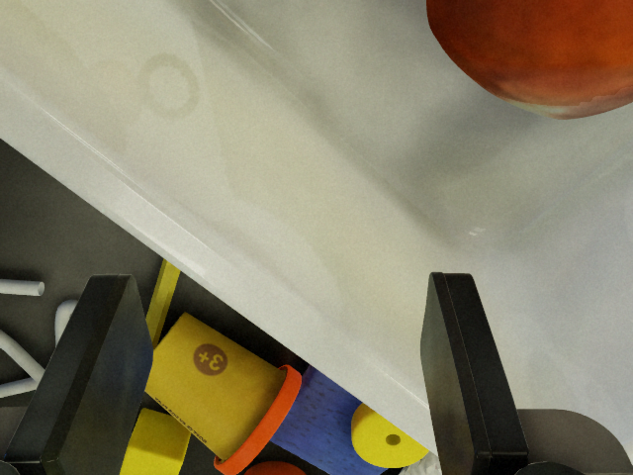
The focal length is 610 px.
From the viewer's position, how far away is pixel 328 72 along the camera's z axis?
0.216m

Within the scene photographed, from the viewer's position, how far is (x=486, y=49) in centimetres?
15.6

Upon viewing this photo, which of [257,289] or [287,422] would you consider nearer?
[257,289]

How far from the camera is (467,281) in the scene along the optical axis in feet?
0.326

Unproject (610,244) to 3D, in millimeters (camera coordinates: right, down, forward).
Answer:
(97, 2, 202)

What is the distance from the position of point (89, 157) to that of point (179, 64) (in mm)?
58

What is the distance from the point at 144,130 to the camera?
0.141 m

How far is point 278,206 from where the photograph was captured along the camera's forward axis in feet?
0.532

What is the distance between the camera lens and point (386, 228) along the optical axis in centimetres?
20.4

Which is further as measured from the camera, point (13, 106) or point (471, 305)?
point (13, 106)

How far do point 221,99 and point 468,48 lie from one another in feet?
0.231

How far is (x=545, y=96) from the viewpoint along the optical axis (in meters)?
0.161

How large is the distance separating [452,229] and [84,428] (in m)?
0.181

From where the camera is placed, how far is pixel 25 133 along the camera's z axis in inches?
4.88

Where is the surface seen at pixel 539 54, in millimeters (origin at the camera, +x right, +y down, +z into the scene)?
(54, -44, 148)

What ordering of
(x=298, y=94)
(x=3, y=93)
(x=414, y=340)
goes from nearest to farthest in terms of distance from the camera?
(x=3, y=93)
(x=414, y=340)
(x=298, y=94)
